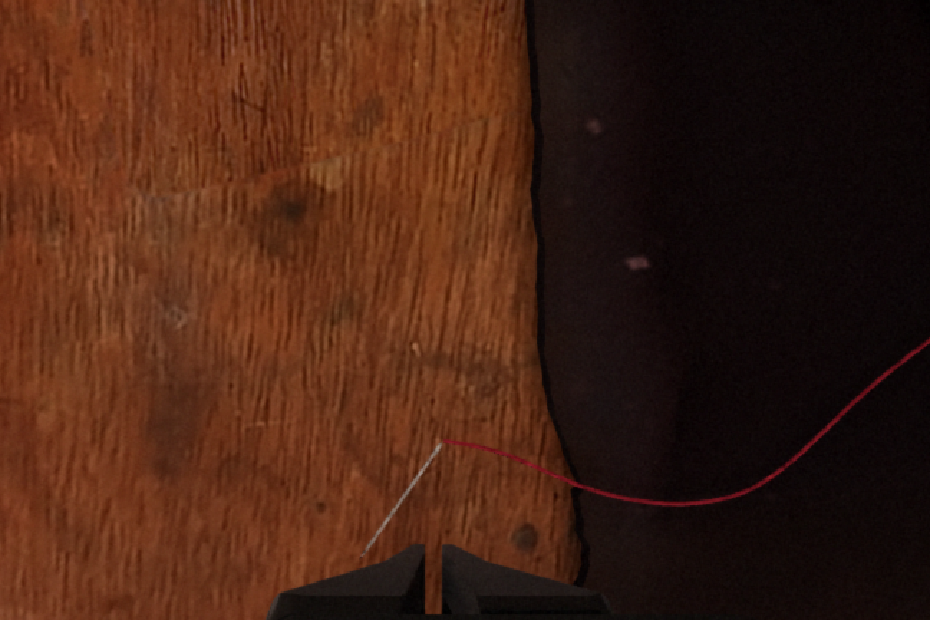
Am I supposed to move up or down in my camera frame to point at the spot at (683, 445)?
Up

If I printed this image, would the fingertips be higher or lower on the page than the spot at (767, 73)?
Lower

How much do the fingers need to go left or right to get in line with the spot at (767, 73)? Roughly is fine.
7 centimetres right

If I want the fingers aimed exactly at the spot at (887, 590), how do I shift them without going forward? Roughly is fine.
11 centimetres right and 1 centimetre down

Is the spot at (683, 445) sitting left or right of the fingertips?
Right

